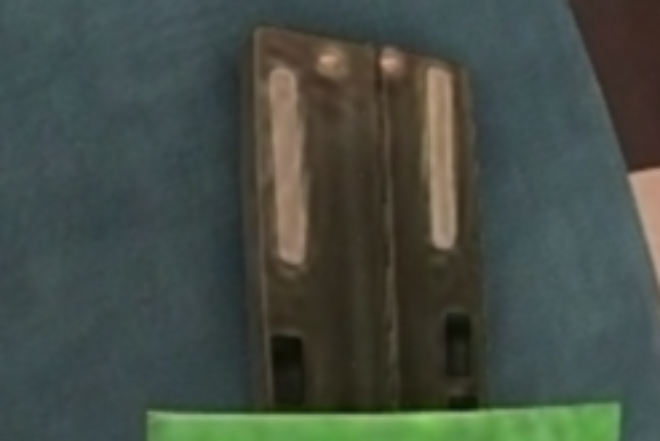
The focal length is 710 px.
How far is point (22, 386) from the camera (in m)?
0.15
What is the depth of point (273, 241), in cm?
15.5
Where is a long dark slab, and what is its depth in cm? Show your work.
Location: (351, 156)
Edges: (243, 221), (480, 212)
Size in the image = sqrt((480 - 243)^2 + (221 - 212)^2) = 237 px
True size ≈ 5.8 cm
Depth = focal length * true size / size in the image = 710 * 5.8 / 237 = 17.4 cm
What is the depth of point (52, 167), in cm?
15.2
